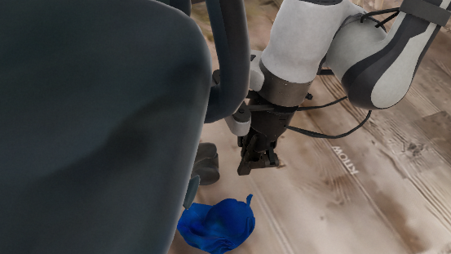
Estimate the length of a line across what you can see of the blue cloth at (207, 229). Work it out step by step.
Real size ≈ 13.5 cm
Opposite edges: (180, 233), (255, 222)
Size in pixels = √((255 - 180)² + (233 - 222)²) = 76 px
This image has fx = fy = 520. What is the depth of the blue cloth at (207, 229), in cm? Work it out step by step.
Depth = focal length × real size / size in pixels = 520 × 13.5 / 76 = 92.4 cm
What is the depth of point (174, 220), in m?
0.469
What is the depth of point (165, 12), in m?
0.662
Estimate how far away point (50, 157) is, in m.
0.464
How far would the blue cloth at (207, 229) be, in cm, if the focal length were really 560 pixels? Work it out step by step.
Depth = focal length × real size / size in pixels = 560 × 13.5 / 76 = 99.5 cm
